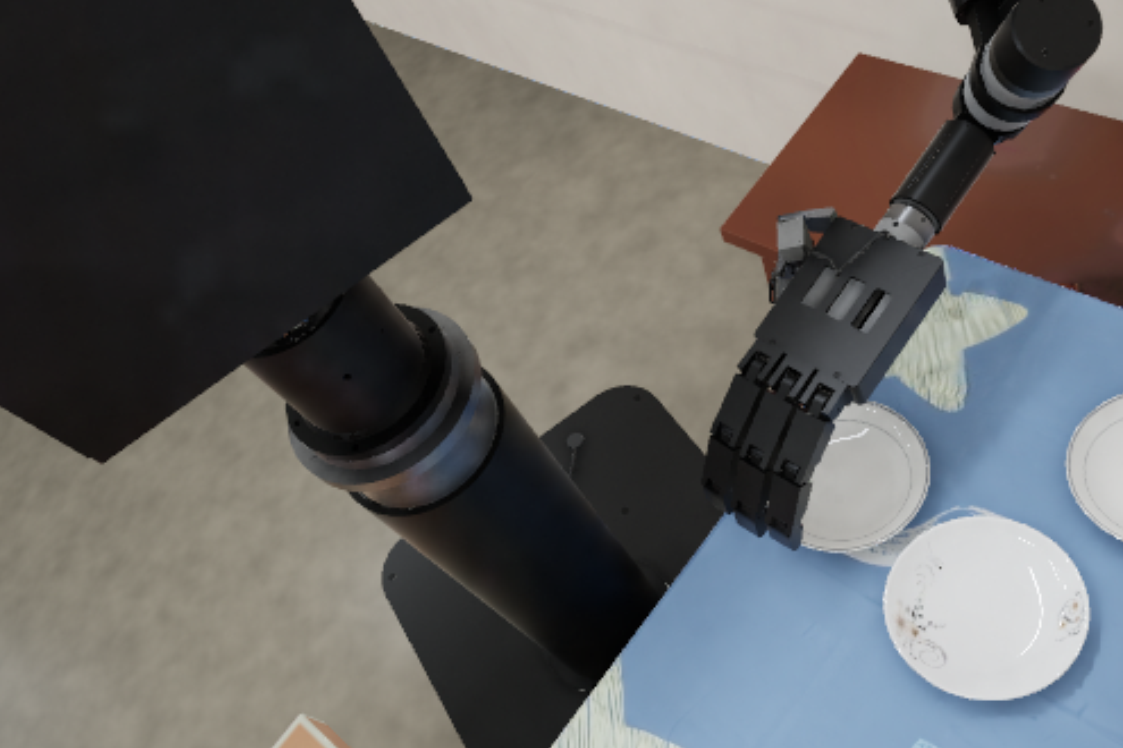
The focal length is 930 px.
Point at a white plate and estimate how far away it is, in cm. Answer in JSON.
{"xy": [963, 622], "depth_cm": 86.0}
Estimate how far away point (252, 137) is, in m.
0.504
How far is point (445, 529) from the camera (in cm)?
84.9
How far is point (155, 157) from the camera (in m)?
0.484
